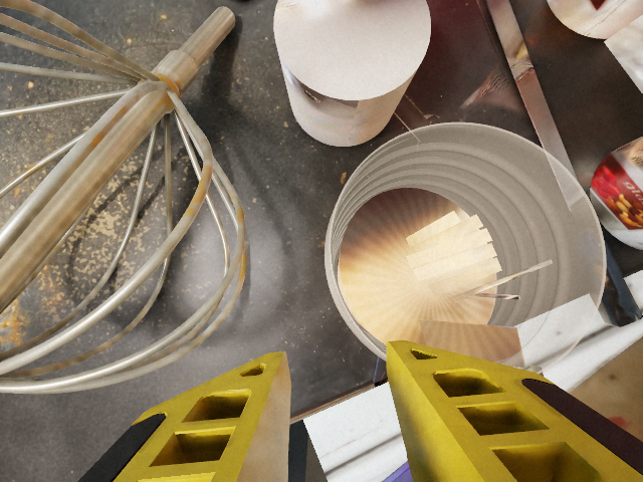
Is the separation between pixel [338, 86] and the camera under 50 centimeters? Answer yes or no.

Yes.

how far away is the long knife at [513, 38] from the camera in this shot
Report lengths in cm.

Approximately 36.4 centimeters.

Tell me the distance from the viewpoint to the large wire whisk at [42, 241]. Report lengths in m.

Approximately 0.206 meters.

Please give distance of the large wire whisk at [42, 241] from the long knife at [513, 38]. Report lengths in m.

Approximately 0.488 meters.

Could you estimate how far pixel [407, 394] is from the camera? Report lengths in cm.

Approximately 7.6 centimeters.

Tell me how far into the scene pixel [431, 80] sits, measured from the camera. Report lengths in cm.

Approximately 36.4 centimeters.

